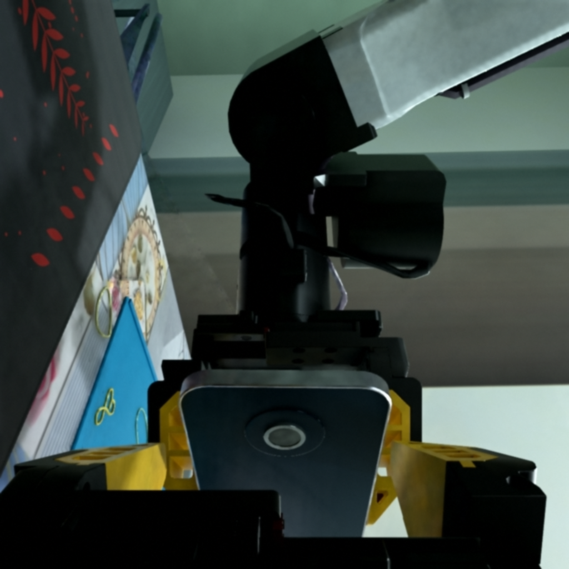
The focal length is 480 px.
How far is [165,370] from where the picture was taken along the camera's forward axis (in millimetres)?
237

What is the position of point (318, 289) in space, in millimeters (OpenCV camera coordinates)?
(19, 3, 268)

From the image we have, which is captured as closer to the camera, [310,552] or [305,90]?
[310,552]

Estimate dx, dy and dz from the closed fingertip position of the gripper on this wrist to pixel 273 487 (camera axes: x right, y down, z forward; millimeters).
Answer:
(-3, 14, 5)

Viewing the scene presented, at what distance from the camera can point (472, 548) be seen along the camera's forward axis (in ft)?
0.352

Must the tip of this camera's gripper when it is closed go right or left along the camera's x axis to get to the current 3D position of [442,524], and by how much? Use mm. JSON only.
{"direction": "right", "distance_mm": 49}

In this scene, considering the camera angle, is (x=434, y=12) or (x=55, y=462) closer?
(x=55, y=462)

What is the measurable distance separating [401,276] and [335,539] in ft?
0.699

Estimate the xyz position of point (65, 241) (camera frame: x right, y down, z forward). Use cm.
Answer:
(-13.4, -2.6, 29.2)

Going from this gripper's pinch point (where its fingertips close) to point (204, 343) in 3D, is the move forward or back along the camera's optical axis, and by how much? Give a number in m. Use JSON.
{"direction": "forward", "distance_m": 0.068}

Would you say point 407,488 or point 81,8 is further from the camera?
point 81,8

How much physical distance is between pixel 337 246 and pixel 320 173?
0.051 metres

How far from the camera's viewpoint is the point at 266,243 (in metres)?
0.292

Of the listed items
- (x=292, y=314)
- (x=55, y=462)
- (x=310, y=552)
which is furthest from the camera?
(x=292, y=314)

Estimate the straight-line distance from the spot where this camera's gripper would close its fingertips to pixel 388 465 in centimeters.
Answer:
8.0

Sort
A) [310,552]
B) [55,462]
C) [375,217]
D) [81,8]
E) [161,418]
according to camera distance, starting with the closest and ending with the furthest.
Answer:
[310,552], [55,462], [161,418], [375,217], [81,8]

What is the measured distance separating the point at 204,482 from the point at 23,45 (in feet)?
0.776

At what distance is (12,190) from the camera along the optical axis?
0.236m

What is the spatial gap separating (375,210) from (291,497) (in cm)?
16.9

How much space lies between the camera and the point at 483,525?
12.4 centimetres

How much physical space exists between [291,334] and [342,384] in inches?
3.16

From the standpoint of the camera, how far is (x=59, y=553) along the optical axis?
0.320 feet

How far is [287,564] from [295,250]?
0.182m

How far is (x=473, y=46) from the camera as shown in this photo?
9.51 inches

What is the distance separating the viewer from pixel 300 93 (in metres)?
0.245

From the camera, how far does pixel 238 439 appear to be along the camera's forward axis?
18.2 centimetres

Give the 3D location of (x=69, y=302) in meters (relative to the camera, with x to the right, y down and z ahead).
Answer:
(-0.133, 0.011, 0.296)
